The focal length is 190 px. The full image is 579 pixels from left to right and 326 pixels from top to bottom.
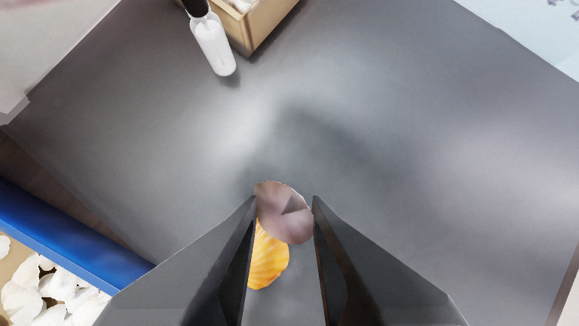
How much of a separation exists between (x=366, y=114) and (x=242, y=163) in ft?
0.45

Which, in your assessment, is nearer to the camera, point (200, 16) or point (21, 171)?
point (200, 16)

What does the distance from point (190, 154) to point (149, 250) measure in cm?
9.3

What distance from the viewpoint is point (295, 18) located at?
0.680 ft

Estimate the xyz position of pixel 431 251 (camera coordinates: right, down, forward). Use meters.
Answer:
(0.135, 0.084, 0.176)

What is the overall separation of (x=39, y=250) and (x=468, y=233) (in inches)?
13.76

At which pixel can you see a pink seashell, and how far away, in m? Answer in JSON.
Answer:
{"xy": [282, 200], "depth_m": 0.111}

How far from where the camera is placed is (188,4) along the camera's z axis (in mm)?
121

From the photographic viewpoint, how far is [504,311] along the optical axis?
0.17m

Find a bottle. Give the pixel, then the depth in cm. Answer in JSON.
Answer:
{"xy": [206, 26], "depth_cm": 13.8}

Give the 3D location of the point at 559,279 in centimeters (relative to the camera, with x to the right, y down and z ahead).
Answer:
(25.7, 11.1, 17.7)

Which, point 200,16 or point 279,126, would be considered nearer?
point 200,16

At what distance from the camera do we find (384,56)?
0.20m

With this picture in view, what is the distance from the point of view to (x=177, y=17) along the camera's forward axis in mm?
201

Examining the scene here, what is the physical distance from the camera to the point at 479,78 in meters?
0.21

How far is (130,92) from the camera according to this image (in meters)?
0.19

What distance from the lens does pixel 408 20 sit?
213 millimetres

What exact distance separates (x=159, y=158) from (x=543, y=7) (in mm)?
408

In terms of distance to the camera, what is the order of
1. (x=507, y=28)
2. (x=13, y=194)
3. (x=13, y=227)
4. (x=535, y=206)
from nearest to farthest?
(x=13, y=227)
(x=13, y=194)
(x=535, y=206)
(x=507, y=28)
